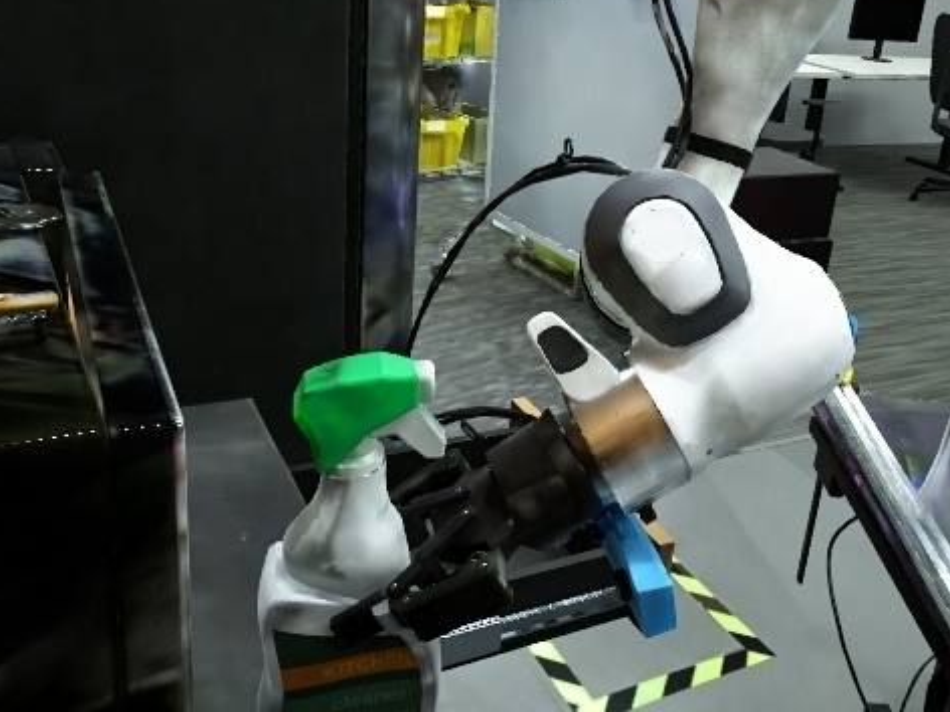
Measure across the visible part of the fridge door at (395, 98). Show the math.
Actual size ~ 6.6 cm
Opposite edges: (362, 98), (422, 99)
Apparent size = sqrt((422 - 362)**2 + (99 - 98)**2) = 60 px
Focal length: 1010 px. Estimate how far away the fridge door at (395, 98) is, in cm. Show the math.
Distance from the camera = focal length * actual size / apparent size = 1010 * 6.6 / 60 = 111.1 cm
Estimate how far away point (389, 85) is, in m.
1.077
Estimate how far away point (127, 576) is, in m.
0.459
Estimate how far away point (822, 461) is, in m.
1.267
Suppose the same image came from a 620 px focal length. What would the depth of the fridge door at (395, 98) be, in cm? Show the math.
Distance from the camera = focal length * actual size / apparent size = 620 * 6.6 / 60 = 68.2 cm
